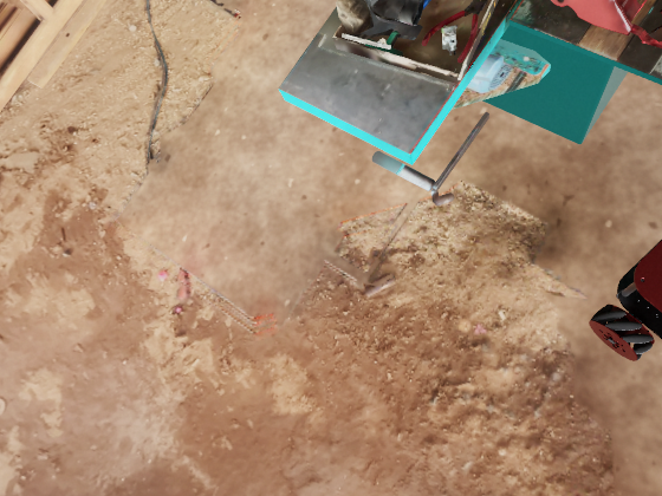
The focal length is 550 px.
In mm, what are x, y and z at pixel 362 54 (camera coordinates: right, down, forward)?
(67, -409, 1173)

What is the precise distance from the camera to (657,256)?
1.539 m

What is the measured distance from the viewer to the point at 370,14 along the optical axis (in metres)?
1.143

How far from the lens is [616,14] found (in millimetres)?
1021

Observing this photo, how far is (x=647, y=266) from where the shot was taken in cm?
153.8

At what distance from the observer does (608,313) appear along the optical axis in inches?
66.55

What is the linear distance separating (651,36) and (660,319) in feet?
3.228

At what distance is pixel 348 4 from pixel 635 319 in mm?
1230

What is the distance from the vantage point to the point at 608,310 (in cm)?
171.9

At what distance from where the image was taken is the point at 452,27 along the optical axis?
1.107 meters

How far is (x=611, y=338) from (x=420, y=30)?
3.768 feet

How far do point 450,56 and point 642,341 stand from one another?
42.38 inches

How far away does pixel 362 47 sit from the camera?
3.761 ft

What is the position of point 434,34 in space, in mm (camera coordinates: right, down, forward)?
(215, -441, 1149)
